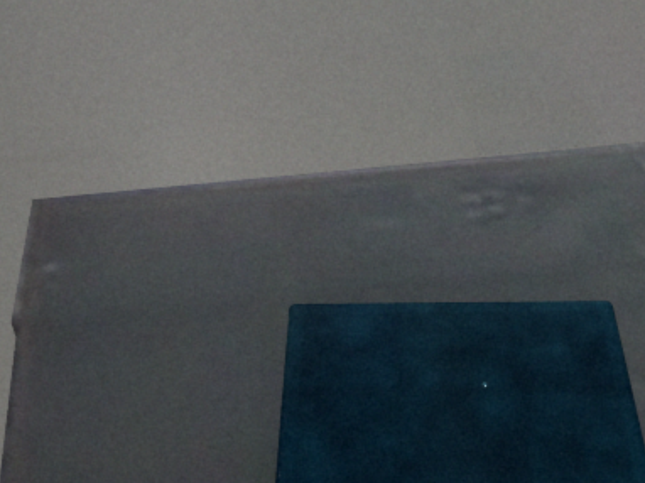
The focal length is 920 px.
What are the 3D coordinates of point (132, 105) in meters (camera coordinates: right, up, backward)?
(-0.061, 0.044, -0.303)

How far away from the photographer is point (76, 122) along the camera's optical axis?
11.74 inches

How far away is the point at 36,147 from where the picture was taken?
291 mm

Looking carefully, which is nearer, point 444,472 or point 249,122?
point 444,472

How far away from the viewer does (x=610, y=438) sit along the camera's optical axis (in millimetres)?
143

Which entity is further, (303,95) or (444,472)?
(303,95)

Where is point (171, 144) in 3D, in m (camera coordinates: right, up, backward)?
(-0.046, 0.030, -0.289)

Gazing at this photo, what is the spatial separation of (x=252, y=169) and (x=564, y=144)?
96 millimetres

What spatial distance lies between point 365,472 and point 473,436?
0.018 m

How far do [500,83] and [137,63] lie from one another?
0.123 metres

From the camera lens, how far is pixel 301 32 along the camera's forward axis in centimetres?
32.7

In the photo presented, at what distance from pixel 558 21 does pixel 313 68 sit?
90mm

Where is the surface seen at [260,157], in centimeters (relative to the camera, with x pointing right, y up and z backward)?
(-1.9, 2.5, -28.2)

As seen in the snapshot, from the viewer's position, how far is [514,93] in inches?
11.72

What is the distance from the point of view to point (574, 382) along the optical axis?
0.151 m

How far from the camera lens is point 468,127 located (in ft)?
0.942

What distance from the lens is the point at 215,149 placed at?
11.26 inches

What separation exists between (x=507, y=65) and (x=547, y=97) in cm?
2.1

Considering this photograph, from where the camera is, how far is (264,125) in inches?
11.52

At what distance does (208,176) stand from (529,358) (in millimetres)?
146
